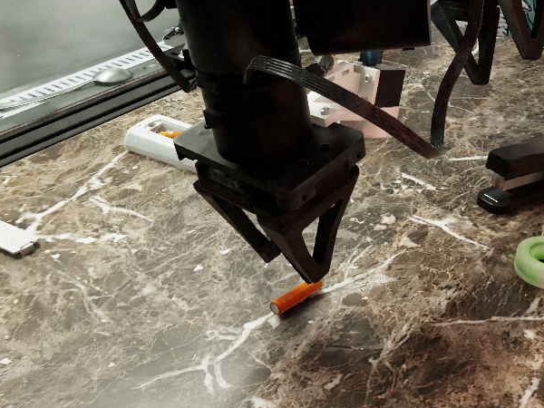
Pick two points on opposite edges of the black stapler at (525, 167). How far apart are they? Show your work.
Physical size: about 5.3 cm
Endpoints: (516, 143), (539, 200)
Size in the image = sqrt((539 - 516)^2 + (200 - 143)^2) = 61 px
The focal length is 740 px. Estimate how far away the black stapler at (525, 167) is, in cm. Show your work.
Depth = focal length * physical size / size in the image = 740 * 5.3 / 61 = 64.3 cm
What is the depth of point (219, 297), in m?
0.520
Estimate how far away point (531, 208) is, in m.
0.616
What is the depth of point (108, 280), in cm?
53.8
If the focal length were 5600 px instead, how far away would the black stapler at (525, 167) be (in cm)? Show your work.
Depth = focal length * physical size / size in the image = 5600 * 5.3 / 61 = 486.6 cm
